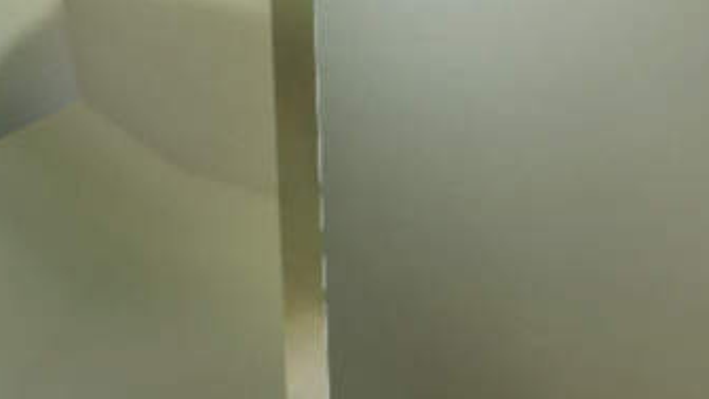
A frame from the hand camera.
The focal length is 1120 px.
Prompt: What is the distance between the camera and the surface at (136, 70)?
Options: 0.860 metres | 0.412 metres
Response: 0.412 metres

Prompt: How far from the camera would you say the surface at (256, 222) is?
Options: 0.583 metres | 0.381 metres
Response: 0.381 metres

Prompt: Quick one: depth of the surface at (136, 36)?
Options: 0.409 metres | 0.244 metres | 0.145 metres | 0.086 metres
Response: 0.409 metres

Prompt: So how far is the surface at (77, 203) from the surface at (66, 121)?
Options: 0.065 metres | 0.258 metres | 0.129 metres
Response: 0.065 metres

Prompt: distance from camera to the surface at (77, 203)?
Options: 0.149 metres | 0.326 metres | 0.716 metres
Response: 0.326 metres

Prompt: Give me the range from the camera to the surface at (66, 121).
Options: 0.382 metres | 0.216 metres | 0.676 metres
Response: 0.382 metres

Prompt: Is the surface at (150, 260) more than 0.2 metres from where the picture was taken?
Options: Yes | No
Response: Yes

Prompt: depth of the surface at (311, 387)
Options: 0.257 metres | 0.126 metres
Response: 0.126 metres

